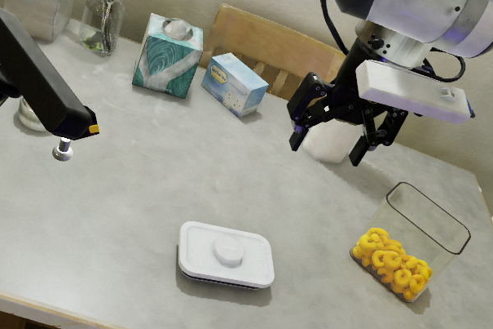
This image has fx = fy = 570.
**Question:** How long is the white lid physically?
**Answer:** 6.3 inches

**Question:** length the light blue box located at (239, 80) please
**Answer:** 5.9 inches

**Question:** What's the minimum gripper opening that fits around the clear container?
**Answer:** 5.9 inches

